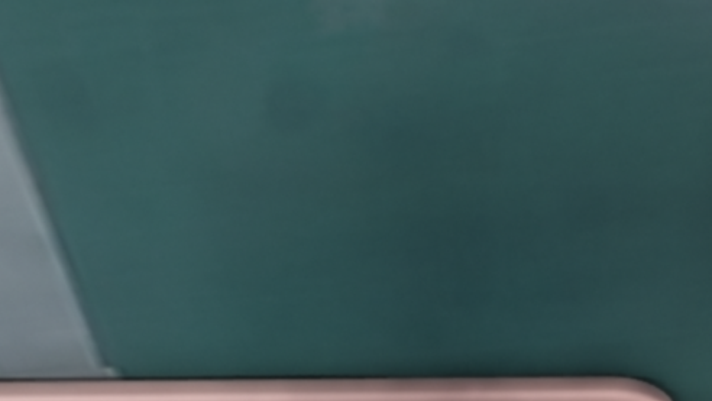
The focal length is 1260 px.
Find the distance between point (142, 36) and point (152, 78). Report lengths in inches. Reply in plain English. About 0.3 inches, straight-line.
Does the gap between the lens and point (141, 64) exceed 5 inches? Yes
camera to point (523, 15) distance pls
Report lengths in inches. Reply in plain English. Roughly 6.2 inches.
